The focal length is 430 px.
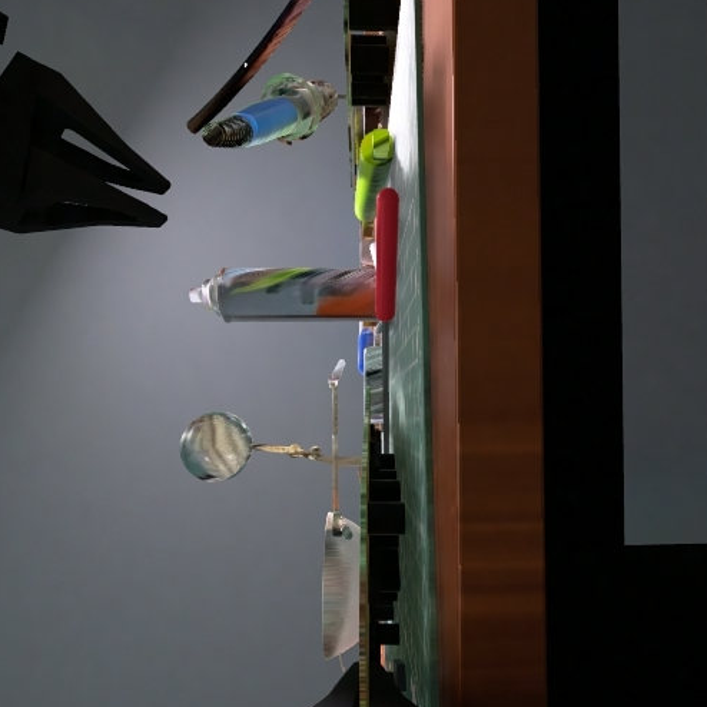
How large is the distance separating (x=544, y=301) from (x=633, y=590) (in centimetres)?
41.7

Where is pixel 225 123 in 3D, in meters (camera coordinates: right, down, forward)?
(-0.054, -0.099, 0.190)

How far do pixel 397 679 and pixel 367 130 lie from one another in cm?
37.5

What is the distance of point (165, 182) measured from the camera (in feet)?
0.920

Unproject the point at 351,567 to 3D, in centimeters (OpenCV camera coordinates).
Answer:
(0.0, 17.1, 34.3)

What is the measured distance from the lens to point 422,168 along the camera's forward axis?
11.9cm

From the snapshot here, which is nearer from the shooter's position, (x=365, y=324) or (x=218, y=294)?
(x=218, y=294)

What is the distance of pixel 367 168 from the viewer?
21.4 centimetres

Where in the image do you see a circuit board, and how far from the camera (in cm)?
(375,561), 14.3 cm

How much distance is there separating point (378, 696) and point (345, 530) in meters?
0.222

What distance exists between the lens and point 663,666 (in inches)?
16.01

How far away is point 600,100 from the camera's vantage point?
674 millimetres

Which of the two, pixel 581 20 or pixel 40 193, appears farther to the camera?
pixel 581 20

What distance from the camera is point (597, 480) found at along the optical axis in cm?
66.2

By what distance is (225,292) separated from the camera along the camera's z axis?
0.356m

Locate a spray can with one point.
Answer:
(248, 292)

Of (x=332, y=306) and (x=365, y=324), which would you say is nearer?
(x=332, y=306)

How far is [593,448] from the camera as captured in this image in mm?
663

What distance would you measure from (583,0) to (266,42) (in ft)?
2.616
